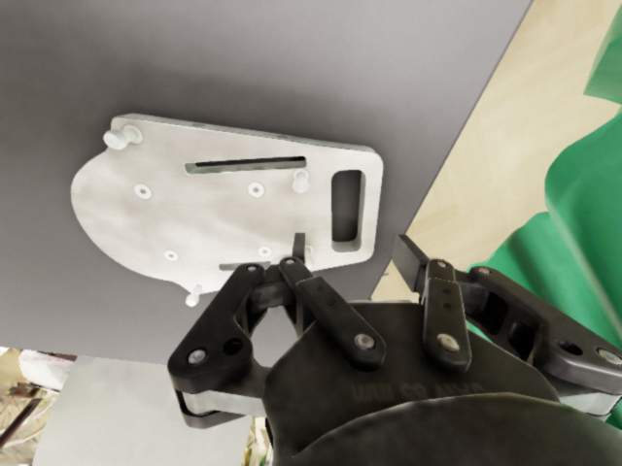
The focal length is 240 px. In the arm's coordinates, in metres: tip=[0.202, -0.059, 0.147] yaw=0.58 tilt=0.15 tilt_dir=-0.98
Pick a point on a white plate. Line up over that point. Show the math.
White plate: at (140, 182)
Going straight down, the gripper lands at: (336, 198)
Gap right in the picture ≈ -0.171 m
Gap up in the picture ≈ 0.024 m
Picture right, in the arm's axes = (cos(yaw), sin(yaw)) = (cos(0.58), sin(0.58)) = (0.836, 0.548)
Picture up, in the arm's axes = (-sin(yaw), cos(yaw)) = (-0.548, 0.836)
Move = gap right · picture right + gap up · picture up = -0.171 · (0.836, 0.548) + 0.024 · (-0.548, 0.836) = (-0.156, -0.074) m
Goal = tip + move = (0.202, -0.059) + (-0.156, -0.074) = (0.046, -0.133) m
Distance to move = √((-0.156)² + (-0.074)²) = 0.173 m
Lined up to begin with (within 0.02 m)? 0.173 ≥ 0.02, so no
